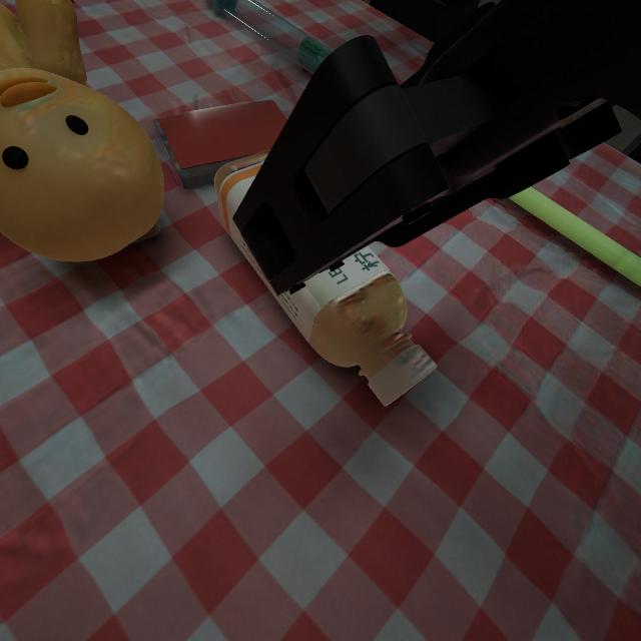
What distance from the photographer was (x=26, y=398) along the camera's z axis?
0.652ft

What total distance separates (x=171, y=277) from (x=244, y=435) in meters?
0.12

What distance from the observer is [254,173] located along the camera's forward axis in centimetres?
22.5

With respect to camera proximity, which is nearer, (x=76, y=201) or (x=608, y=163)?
(x=76, y=201)

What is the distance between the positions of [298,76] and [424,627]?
49.1 centimetres

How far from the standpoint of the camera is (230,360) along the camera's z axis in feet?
0.74

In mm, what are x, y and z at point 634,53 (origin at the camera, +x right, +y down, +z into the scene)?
(41, -35, 45)

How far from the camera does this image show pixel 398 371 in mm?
186

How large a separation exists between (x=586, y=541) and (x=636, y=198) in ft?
1.17

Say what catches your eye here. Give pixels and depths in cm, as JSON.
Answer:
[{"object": "long toy", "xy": [549, 215], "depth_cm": 30.7}]

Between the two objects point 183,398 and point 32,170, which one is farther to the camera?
point 183,398

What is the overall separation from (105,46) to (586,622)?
2.032 feet

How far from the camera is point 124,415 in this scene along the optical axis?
20.1 centimetres

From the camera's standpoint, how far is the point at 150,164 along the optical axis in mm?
205

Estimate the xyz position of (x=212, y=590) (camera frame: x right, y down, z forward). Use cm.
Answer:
(-5.3, 13.3, 16.9)

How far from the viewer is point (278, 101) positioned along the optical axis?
364 mm

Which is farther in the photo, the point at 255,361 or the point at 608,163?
the point at 608,163

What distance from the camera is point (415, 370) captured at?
0.18 m
